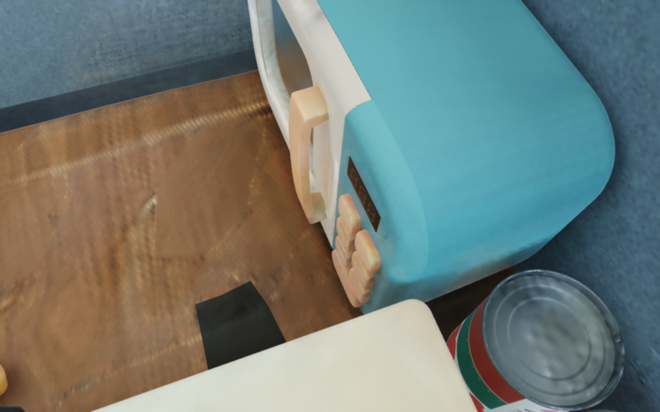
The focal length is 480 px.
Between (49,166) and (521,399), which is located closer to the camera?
(521,399)

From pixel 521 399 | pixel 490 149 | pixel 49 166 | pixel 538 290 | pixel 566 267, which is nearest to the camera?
pixel 490 149

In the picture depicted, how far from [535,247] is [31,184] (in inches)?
13.13

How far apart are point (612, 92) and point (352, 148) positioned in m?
0.12

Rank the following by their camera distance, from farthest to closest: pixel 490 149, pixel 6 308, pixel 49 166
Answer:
pixel 49 166
pixel 6 308
pixel 490 149

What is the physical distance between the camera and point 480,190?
0.19 meters

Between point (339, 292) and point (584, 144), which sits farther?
point (339, 292)

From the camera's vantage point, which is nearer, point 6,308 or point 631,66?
point 631,66

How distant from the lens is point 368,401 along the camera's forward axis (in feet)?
0.60

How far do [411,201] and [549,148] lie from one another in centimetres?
6.2

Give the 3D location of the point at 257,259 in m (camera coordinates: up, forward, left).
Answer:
(-0.036, 0.320, 0.048)

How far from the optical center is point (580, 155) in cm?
19.7

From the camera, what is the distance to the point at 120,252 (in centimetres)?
32.0

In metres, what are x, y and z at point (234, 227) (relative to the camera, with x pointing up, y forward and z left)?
(-0.015, 0.331, 0.065)

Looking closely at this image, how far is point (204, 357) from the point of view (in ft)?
0.95

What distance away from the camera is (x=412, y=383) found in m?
0.19

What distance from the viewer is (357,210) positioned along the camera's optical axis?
0.23m

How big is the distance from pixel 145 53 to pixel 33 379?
0.25 meters

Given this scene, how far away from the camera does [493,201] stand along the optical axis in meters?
0.19

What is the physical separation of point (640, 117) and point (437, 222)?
9.8cm

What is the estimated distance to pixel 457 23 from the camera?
216 millimetres

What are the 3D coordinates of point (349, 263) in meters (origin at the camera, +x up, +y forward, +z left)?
(-0.032, 0.268, -0.011)

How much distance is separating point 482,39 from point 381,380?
0.493 feet
